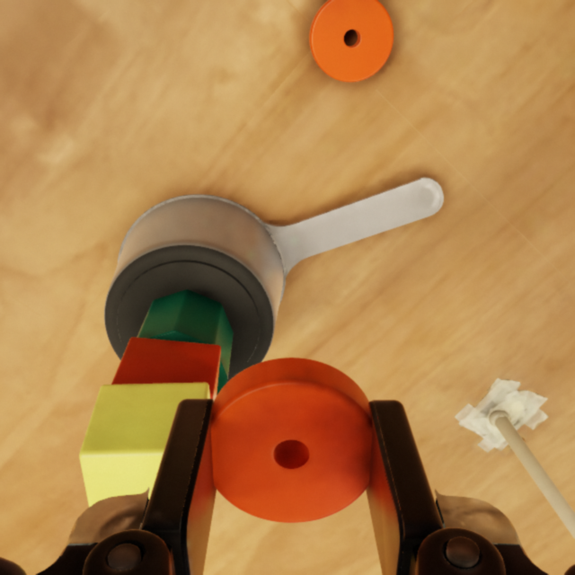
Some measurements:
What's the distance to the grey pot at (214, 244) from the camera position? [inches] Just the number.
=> 10.2
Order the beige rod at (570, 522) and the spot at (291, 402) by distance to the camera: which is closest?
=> spot at (291, 402)
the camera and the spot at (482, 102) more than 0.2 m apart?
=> yep
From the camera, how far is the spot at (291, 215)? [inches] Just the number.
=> 12.2
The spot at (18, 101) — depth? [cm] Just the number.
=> 28.5
